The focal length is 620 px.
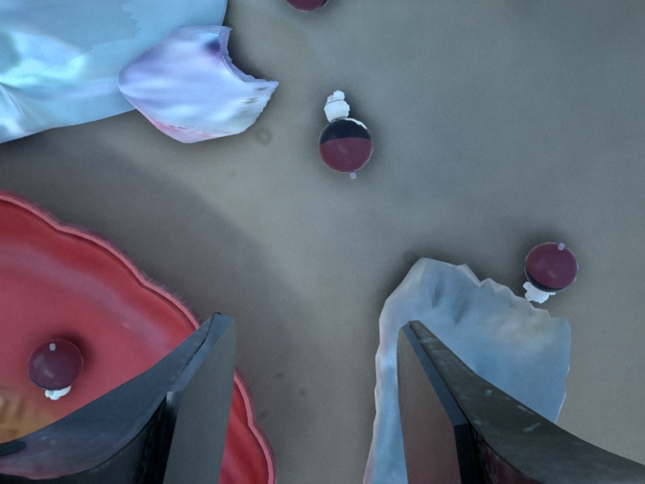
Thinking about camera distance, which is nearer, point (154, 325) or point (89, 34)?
point (89, 34)

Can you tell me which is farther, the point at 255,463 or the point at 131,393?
the point at 255,463

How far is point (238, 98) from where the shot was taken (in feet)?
0.742

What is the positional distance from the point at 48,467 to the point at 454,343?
0.549 ft

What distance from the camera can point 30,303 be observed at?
25.3cm

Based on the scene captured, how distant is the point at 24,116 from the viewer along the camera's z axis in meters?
0.222

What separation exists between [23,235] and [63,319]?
45 mm

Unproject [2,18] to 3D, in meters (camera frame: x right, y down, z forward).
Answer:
(-0.090, -0.063, 0.174)

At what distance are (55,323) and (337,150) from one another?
0.449 ft

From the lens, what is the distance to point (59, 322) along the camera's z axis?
25.6 cm

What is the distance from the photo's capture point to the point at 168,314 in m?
0.228

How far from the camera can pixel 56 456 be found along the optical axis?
0.071 m

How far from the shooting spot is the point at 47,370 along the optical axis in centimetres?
24.3

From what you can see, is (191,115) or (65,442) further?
(191,115)

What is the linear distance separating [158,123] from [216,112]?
21 mm

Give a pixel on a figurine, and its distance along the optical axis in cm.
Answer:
[338,140], 22.5 cm

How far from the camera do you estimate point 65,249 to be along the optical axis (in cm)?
22.7

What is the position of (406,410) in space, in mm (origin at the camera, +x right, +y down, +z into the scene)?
(18, 36, 135)

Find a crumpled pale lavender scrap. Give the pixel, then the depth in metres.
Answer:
[202, 73], 0.216 metres
